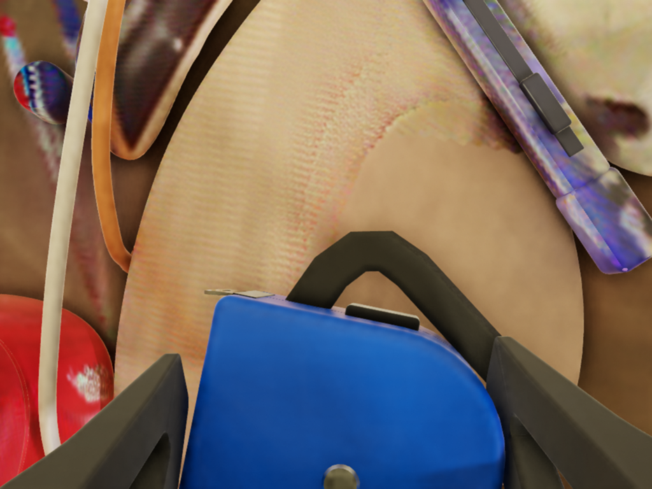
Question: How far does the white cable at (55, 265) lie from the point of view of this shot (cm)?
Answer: I'd say 11.8 cm.

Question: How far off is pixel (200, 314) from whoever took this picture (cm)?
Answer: Roughly 17.3 cm.

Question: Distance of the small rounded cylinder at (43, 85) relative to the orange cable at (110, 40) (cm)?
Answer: Best guess: 4.6 cm.

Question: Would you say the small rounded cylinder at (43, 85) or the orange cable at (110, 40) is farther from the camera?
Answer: Probably the small rounded cylinder.

